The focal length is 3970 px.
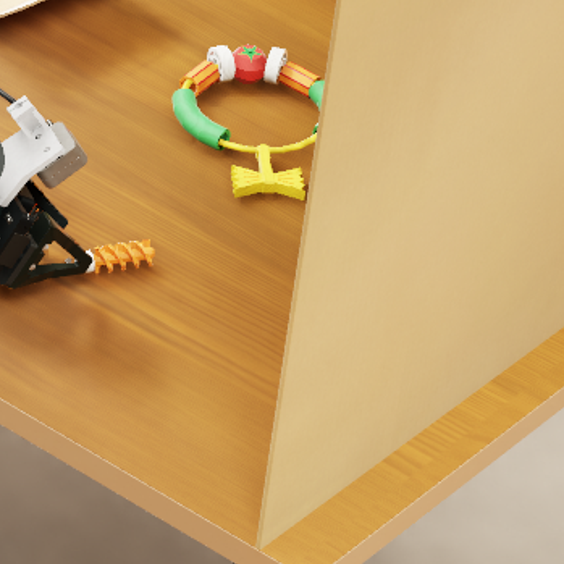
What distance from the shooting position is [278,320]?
3312mm

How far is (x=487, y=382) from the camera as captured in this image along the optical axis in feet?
10.736

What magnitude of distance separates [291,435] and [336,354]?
0.071 meters

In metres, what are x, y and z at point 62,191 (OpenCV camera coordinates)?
(-0.190, -0.078, 3.430)

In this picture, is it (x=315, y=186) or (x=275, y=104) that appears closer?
(x=315, y=186)

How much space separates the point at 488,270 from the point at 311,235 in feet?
1.020

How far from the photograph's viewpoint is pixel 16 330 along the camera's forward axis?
3.263m

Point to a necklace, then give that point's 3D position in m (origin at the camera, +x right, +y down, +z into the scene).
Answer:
(267, 185), at (-0.013, -0.084, 3.452)

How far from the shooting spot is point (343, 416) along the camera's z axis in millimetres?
3083

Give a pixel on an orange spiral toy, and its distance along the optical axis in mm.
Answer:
[134, 249], 3343 mm

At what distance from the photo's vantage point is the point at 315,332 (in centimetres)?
298.0

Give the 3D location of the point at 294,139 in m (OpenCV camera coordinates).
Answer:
(0.012, -0.127, 3.533)

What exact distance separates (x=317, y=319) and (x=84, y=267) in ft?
1.249

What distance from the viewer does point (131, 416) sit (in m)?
3.187

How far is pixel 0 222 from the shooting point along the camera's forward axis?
127.53 inches

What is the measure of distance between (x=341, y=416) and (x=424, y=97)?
0.280 meters

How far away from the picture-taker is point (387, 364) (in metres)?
3.104

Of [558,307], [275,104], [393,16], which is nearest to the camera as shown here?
[393,16]
